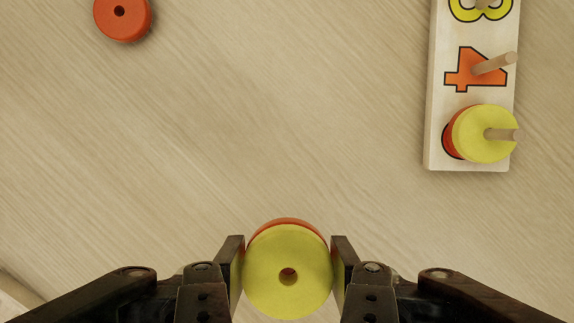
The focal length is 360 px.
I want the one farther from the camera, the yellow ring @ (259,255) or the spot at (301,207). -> spot at (301,207)
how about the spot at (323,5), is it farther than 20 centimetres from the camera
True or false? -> True.
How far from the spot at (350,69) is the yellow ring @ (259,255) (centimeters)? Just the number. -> 15.9
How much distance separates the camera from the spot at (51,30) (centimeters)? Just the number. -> 25.1
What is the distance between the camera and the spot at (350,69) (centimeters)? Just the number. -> 24.8
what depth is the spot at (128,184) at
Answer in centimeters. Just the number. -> 25.9
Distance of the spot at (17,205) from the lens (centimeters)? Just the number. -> 26.2
